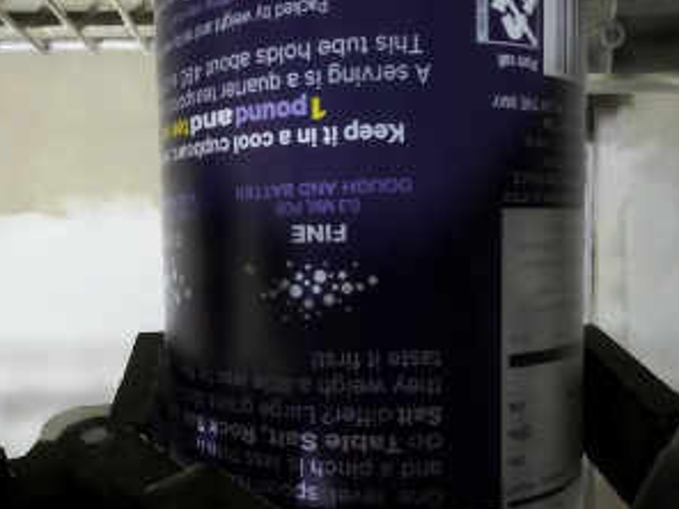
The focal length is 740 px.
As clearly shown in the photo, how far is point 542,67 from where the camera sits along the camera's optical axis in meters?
0.12

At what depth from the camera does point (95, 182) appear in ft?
1.26

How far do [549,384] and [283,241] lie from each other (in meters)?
0.05

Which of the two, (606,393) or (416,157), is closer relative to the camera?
(416,157)

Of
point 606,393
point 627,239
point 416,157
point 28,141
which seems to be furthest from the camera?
point 627,239

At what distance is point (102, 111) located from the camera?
0.39 meters

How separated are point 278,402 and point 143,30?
0.32m

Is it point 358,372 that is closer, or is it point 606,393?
point 358,372

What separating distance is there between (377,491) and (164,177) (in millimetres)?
69

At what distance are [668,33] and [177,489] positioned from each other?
311 millimetres

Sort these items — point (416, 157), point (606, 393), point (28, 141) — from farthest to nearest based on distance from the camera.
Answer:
point (28, 141) > point (606, 393) > point (416, 157)

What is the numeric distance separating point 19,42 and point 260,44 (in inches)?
10.97

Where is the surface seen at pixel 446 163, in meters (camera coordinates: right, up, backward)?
(0.016, 0.014, -0.117)

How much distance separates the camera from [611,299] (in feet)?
1.34

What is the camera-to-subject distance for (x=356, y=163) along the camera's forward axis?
11.6 centimetres

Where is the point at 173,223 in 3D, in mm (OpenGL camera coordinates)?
(-31, 6, -136)

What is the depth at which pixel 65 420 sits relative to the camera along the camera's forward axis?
0.399 feet

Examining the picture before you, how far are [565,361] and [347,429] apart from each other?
41 millimetres

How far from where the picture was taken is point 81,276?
15.09 inches

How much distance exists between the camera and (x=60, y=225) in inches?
15.05

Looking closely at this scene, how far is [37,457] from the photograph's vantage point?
0.11m

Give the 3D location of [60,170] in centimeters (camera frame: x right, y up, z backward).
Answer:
(-14.8, 4.5, -38.3)
